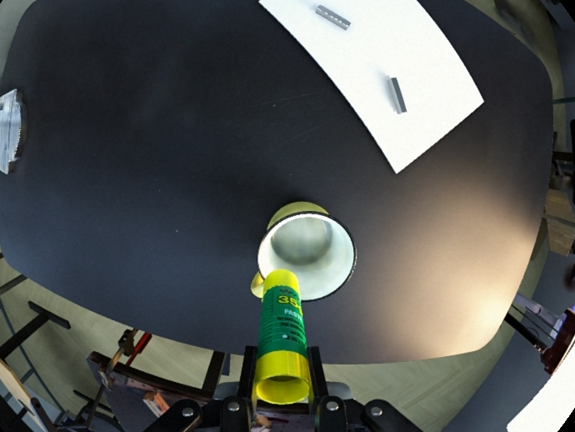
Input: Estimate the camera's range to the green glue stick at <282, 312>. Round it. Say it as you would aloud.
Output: Fifteen centimetres.
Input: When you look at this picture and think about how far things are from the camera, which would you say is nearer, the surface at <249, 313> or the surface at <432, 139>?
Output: The surface at <432, 139>.
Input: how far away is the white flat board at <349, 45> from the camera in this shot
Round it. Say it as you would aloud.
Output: Twenty-five centimetres.
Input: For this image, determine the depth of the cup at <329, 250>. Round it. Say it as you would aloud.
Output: Thirty centimetres.
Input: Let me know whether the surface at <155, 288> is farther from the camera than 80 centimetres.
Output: Nope.
